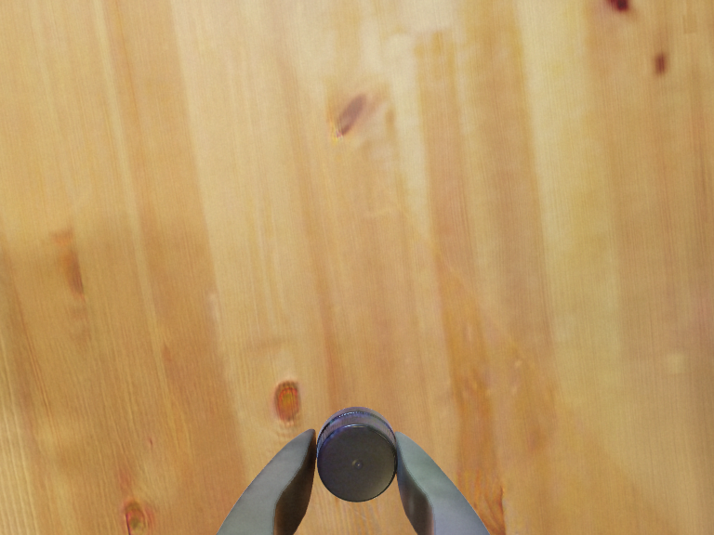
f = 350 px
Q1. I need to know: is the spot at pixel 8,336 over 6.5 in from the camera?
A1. yes

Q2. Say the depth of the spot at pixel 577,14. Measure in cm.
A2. approximately 24.3 cm

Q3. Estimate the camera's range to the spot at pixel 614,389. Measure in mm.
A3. approximately 258 mm

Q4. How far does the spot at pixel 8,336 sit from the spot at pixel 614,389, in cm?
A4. approximately 43.9 cm

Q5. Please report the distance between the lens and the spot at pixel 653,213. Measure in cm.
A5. approximately 25.2 cm

